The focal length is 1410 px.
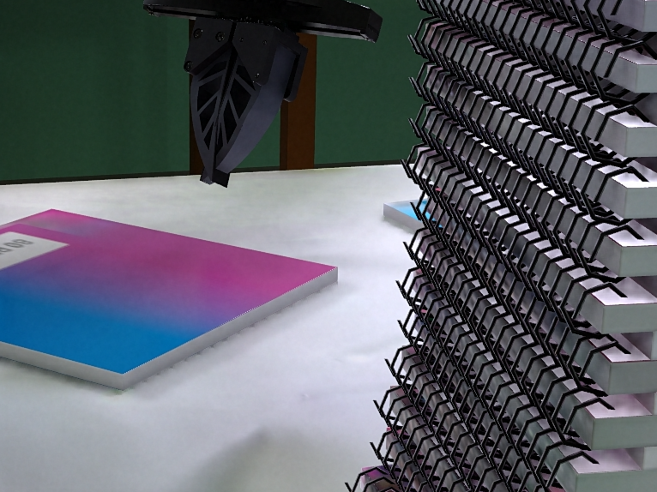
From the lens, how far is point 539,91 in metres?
0.284

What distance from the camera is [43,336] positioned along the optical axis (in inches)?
24.79

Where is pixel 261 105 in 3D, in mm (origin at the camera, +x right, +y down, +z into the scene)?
(-37, -77, 780)

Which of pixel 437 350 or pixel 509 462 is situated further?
pixel 437 350

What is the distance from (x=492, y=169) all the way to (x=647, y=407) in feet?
0.256

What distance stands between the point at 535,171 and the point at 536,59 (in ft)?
0.084

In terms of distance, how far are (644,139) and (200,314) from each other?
1.404ft

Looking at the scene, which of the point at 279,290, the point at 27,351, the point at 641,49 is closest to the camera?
the point at 641,49

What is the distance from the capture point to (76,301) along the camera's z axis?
0.676 m

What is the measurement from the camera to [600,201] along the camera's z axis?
26.8 centimetres

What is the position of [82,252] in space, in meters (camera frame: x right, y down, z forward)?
(-0.130, 0.003, 0.750)

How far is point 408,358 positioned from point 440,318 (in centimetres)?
2.2

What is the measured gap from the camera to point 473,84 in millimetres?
327

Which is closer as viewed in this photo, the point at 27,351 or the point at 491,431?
the point at 491,431

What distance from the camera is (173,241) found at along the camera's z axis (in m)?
0.774

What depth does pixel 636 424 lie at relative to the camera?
27.1cm

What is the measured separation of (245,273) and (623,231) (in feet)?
1.523

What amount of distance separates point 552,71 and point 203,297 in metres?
0.422

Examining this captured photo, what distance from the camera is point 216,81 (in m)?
0.793

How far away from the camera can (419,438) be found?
0.374 meters

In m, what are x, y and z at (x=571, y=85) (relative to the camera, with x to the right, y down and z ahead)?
(0.048, -0.032, 0.279)

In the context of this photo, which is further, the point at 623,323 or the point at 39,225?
the point at 39,225

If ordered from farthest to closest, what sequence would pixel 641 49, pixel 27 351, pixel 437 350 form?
pixel 27 351 → pixel 437 350 → pixel 641 49
